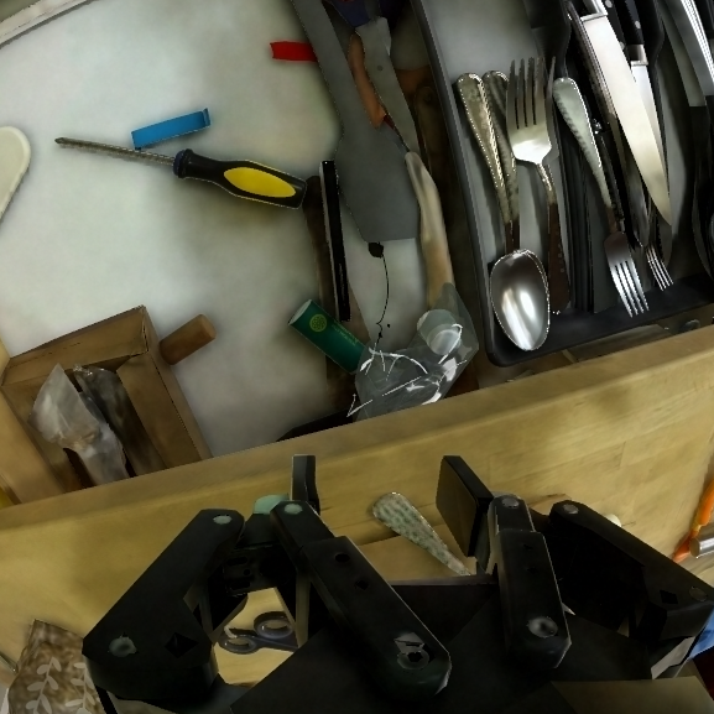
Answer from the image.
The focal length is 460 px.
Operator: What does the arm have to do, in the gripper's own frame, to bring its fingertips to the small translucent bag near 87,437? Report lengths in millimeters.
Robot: 206 millimeters left, then 55 millimeters down, then 193 millimeters forward
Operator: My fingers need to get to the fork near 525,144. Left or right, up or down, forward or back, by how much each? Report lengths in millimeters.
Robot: 149 millimeters right, then 185 millimeters up, then 171 millimeters forward
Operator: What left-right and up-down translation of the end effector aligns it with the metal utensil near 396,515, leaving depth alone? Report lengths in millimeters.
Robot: 23 millimeters right, then 45 millimeters down
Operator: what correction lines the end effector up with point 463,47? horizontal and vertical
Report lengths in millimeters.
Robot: 96 millimeters right, then 254 millimeters up
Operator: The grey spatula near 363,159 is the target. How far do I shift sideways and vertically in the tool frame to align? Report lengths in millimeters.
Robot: 23 millimeters right, then 161 millimeters up
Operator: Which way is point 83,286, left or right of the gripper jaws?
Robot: left
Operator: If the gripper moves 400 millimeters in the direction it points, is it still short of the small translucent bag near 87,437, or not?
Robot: no
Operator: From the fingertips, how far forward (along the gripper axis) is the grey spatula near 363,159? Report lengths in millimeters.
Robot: 185 millimeters
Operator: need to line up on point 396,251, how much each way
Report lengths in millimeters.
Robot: 55 millimeters right, then 93 millimeters up
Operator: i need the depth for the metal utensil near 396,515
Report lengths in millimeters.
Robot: 228 millimeters
